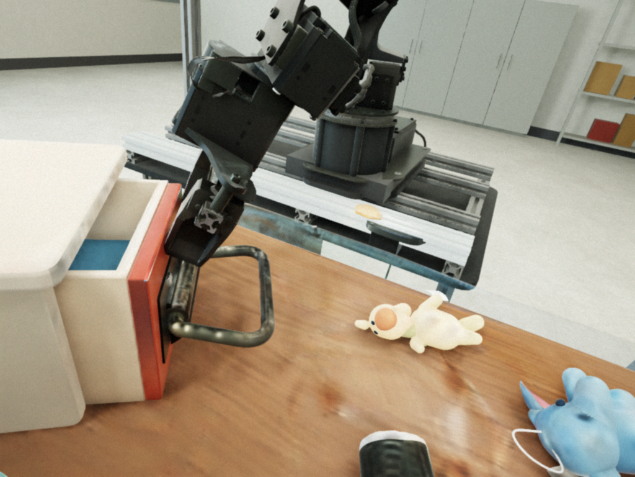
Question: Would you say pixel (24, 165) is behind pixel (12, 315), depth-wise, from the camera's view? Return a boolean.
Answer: true

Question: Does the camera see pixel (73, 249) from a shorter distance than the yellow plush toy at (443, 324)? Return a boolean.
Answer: true

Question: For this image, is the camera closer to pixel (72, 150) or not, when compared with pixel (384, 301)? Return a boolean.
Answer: true

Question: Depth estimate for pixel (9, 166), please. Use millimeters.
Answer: ~213 millimetres

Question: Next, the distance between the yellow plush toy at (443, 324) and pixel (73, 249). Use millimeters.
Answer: ~222 millimetres

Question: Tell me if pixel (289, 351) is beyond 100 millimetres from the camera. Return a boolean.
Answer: true

